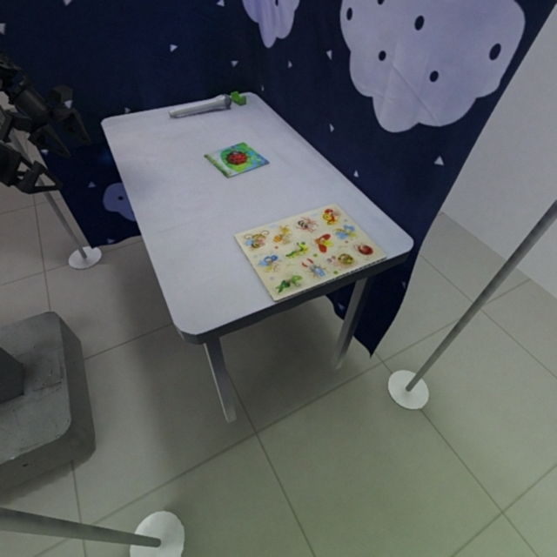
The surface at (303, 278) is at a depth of 74.3 centimeters.
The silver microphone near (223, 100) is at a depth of 124.7 centimeters.
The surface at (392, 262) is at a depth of 82.2 centimeters.
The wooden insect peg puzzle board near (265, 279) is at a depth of 73.9 centimeters.
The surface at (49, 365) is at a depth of 112.9 centimeters.
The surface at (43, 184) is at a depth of 141.4 centimeters.
